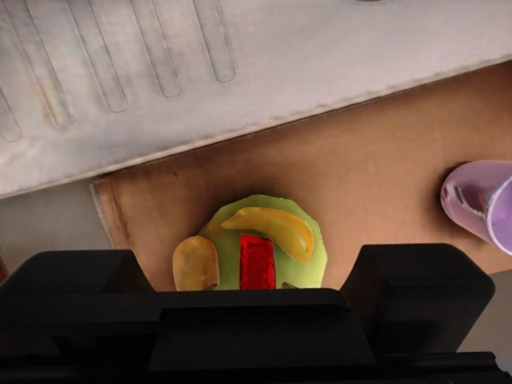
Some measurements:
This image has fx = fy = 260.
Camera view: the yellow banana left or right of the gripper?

Right

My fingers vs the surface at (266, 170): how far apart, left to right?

1.2 cm right

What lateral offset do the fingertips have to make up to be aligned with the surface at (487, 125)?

15.9 cm right

